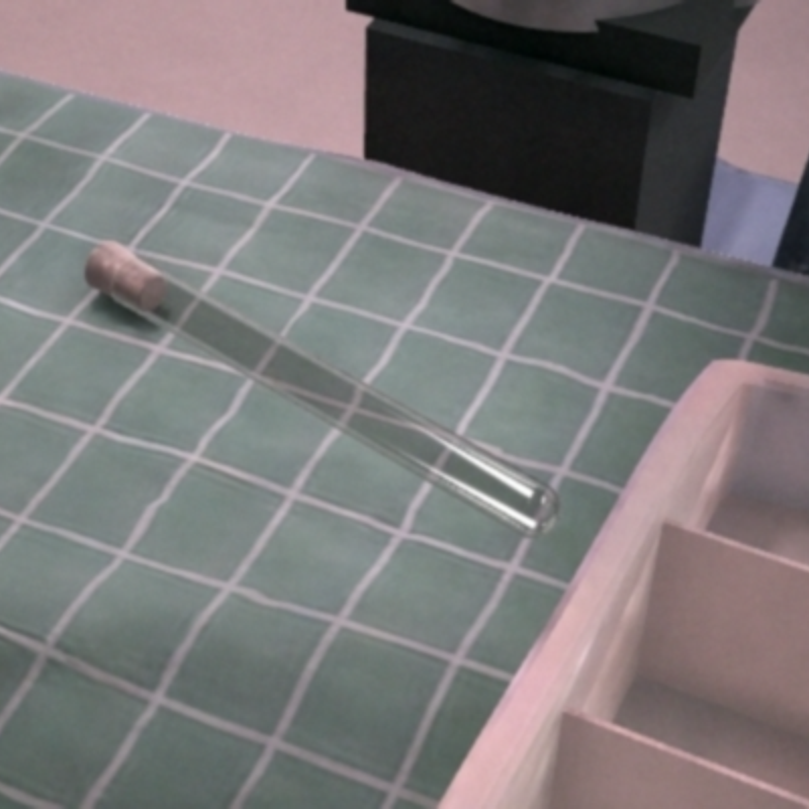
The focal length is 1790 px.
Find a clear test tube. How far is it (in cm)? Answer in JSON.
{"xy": [541, 516], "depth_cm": 58.0}
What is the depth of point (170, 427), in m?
0.64
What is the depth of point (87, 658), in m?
0.56
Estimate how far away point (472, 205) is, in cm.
73.0
